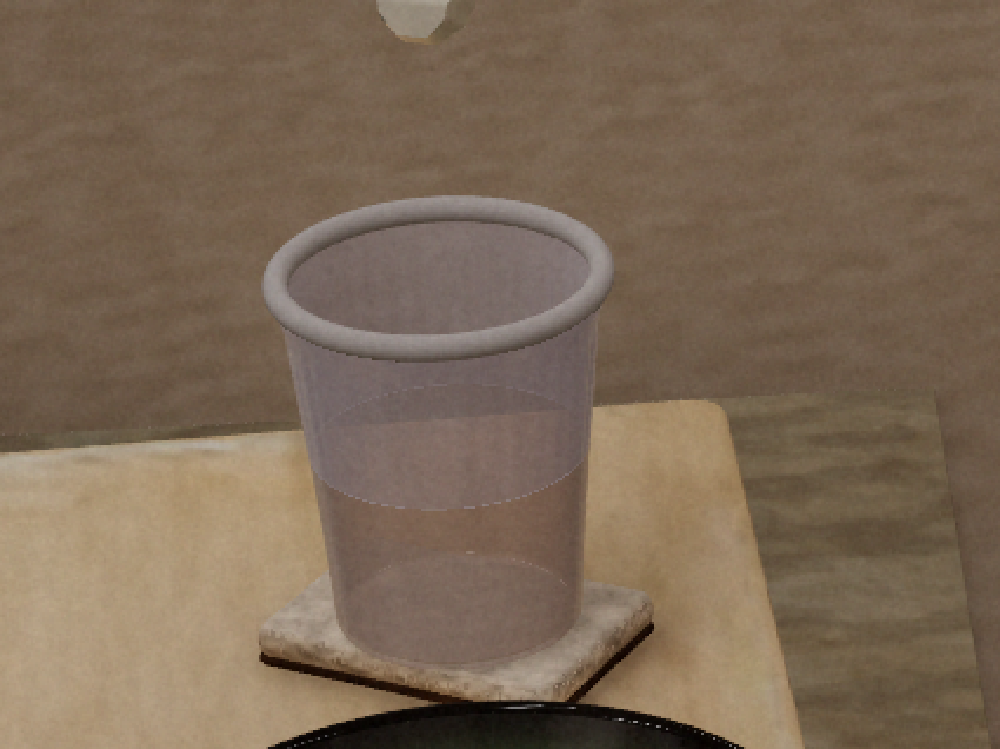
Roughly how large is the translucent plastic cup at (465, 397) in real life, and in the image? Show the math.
True span ~ 14.6 cm
Edge pixels: (420, 198), (524, 656)
Span in pixels = sqrt((524 - 420)**2 + (656 - 198)**2) = 470 px
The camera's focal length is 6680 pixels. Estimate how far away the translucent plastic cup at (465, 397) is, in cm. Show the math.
Depth = focal length * true span / span in pixels = 6680 * 14.6 / 470 = 207.5 cm
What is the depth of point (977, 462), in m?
3.15
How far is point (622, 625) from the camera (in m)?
2.07
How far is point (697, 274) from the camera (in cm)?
334.9
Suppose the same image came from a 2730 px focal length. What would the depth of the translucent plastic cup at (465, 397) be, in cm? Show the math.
Depth = focal length * true span / span in pixels = 2730 * 14.6 / 470 = 84.8 cm
